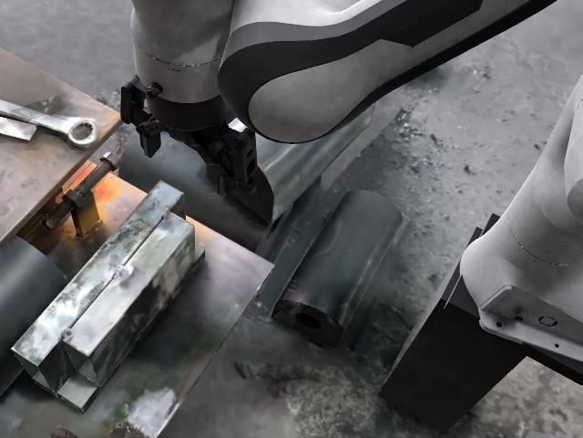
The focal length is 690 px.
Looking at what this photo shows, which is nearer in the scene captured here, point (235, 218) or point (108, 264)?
point (108, 264)

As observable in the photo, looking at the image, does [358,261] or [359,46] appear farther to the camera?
[358,261]

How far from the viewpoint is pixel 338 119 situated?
46.9cm

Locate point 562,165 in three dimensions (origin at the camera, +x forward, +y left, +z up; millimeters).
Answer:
(761, -299, 59)

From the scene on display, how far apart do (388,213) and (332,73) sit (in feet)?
3.165

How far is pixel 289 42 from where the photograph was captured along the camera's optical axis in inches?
16.94

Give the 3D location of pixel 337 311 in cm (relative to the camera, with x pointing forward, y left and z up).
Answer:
(125.9, -8.4, -16.9)

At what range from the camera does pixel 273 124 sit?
0.464 meters

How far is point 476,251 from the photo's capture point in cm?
93.0

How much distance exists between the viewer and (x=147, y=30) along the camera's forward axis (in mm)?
531

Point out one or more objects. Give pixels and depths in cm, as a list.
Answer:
- rectangular metal tubes [86, 335]: 75.2 cm
- silver combination spanner [24, 113]: 83.6 cm
- threaded metal bolt [107, 164]: 91.7 cm

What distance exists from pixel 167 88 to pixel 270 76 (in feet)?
0.523

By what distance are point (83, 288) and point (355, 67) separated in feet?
1.561

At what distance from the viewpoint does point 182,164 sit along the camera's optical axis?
3.956ft

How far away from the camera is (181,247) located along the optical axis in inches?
32.96

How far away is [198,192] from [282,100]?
76.4 centimetres

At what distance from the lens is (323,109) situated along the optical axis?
0.454 metres

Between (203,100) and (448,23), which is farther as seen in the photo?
(203,100)
